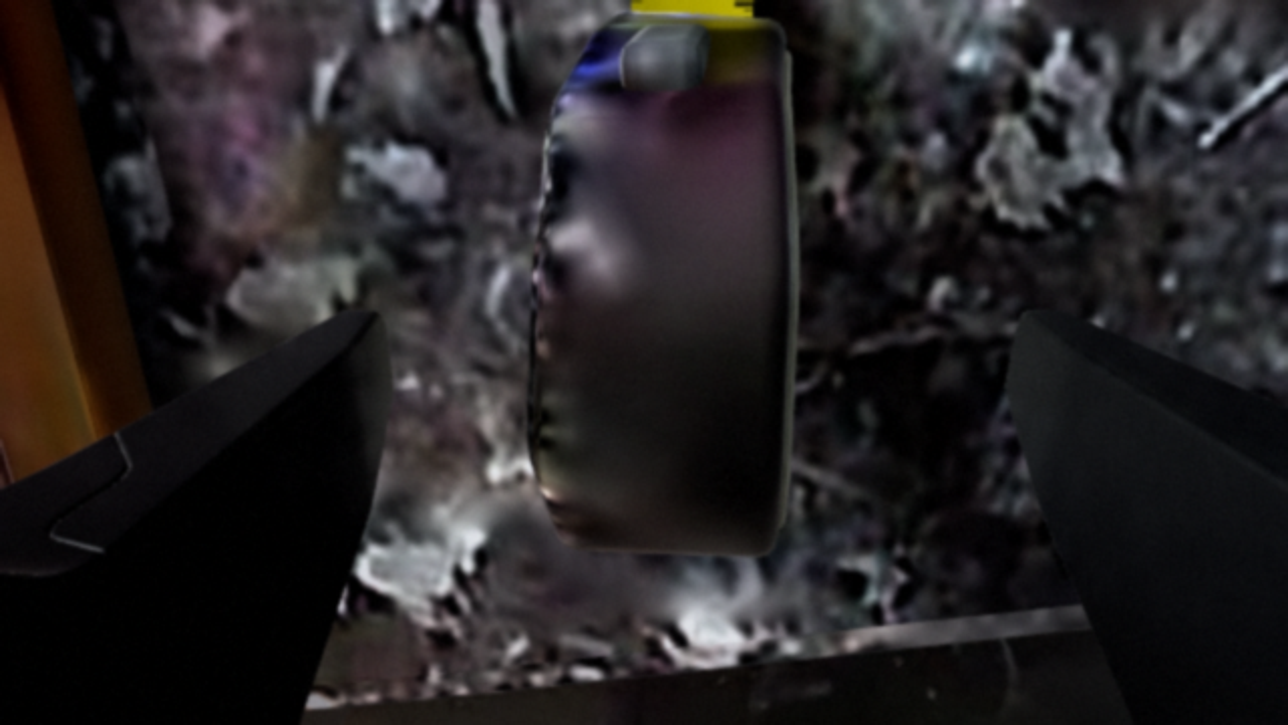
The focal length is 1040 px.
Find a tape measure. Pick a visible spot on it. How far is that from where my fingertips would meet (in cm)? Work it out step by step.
Where the fingertips would meet: at (700, 356), depth ~ 11.4 cm
Tape measure: at (626, 268), depth ~ 11.7 cm
Ahead = object depth - fingertip depth = 11.7 - 11.4 = 0.3 cm
Right of the fingertips ~ -0.8 cm
Down from the fingertips ~ -1.0 cm
Straight-line distance = sqrt(ahead**2 + right**2 + down**2) = sqrt(0.3**2 + (-0.8)**2 + (-1.0)**2) = 1.3 cm
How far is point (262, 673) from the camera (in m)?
0.084
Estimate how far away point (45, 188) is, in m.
0.157
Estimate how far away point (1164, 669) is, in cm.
8.7
